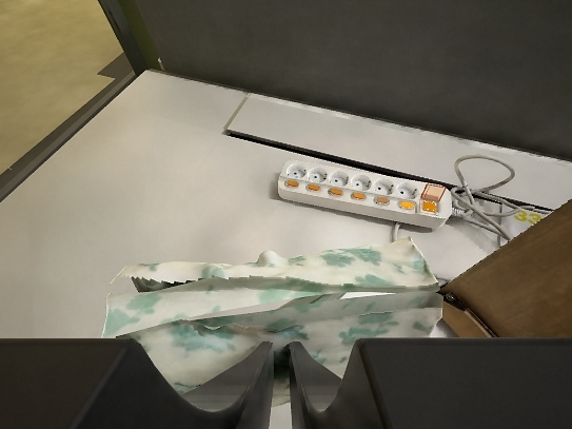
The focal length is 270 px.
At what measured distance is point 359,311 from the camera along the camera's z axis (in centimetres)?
11.4

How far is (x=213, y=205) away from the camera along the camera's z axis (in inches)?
20.94

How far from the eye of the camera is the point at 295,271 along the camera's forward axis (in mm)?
104

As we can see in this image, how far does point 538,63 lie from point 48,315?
0.932 metres

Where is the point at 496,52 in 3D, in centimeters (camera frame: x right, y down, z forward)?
(38.3, -29.4, 47.4)

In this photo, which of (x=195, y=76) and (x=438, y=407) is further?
(x=195, y=76)

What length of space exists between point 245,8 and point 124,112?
389mm

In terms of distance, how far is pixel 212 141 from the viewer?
0.623 m

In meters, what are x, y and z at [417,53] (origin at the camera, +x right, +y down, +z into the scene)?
(0.262, -0.319, 0.519)

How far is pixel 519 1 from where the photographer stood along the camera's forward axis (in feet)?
1.346

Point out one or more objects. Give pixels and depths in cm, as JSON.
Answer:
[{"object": "white power cable", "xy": [488, 219], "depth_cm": 45.2}, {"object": "white power strip", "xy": [340, 196], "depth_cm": 48.9}]

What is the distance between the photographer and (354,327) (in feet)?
0.349

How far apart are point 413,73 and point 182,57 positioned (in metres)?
0.586

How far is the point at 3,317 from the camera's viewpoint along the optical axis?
0.429 m

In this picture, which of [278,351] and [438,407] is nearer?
[438,407]

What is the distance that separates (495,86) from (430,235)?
33.0 centimetres

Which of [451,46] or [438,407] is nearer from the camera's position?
[438,407]

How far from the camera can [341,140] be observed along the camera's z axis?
617 millimetres
